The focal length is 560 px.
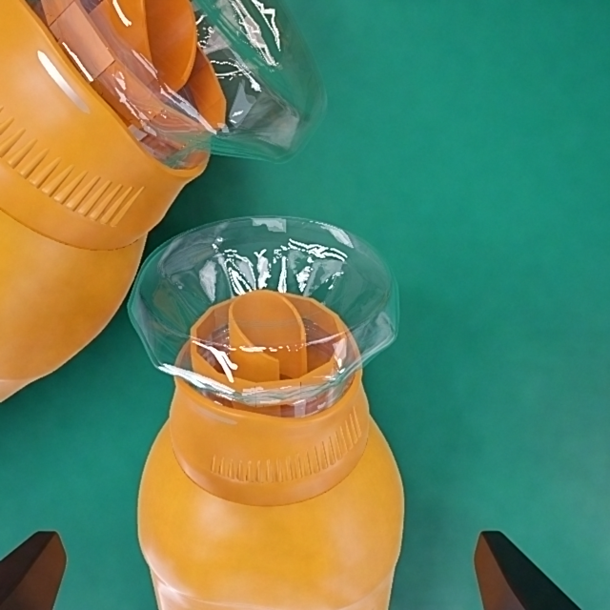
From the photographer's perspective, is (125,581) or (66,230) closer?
(66,230)

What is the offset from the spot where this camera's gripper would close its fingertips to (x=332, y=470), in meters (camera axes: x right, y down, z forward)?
(0.014, -0.007, 0.026)

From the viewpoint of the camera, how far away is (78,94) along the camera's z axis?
0.09 metres

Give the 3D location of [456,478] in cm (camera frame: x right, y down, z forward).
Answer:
(5.9, 6.8, 21.7)

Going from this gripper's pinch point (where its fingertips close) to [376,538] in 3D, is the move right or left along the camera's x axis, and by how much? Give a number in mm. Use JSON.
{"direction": "right", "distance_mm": 27}

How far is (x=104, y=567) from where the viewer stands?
285 mm

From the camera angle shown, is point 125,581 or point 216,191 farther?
point 125,581

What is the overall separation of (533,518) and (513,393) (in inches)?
2.76

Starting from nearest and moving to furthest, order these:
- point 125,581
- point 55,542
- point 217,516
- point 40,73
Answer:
point 40,73, point 55,542, point 217,516, point 125,581

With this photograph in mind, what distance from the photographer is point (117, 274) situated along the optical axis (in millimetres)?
126

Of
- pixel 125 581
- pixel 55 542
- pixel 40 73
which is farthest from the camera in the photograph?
pixel 125 581

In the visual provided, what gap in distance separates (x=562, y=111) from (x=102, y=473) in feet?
0.72

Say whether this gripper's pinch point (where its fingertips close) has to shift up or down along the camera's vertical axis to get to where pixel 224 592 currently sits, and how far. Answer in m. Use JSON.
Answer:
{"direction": "down", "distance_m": 0.029}

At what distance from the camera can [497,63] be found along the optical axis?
133 millimetres

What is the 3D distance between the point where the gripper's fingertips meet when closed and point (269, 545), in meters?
0.03

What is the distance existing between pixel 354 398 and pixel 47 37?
0.10 m

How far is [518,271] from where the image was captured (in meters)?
0.16

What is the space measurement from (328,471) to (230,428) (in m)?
0.03

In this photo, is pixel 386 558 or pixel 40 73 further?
pixel 386 558

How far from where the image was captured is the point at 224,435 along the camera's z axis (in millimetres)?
131

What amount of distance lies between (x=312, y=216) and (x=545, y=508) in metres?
0.15

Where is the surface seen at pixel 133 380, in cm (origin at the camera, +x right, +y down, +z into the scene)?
(-6.4, 2.8, 20.6)

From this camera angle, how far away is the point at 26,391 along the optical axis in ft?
0.71

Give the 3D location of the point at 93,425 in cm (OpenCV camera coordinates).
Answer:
(-8.5, 4.8, 22.3)

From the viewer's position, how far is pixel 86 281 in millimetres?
117

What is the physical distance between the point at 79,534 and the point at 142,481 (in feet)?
0.43

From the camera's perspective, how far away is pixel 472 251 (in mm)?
161
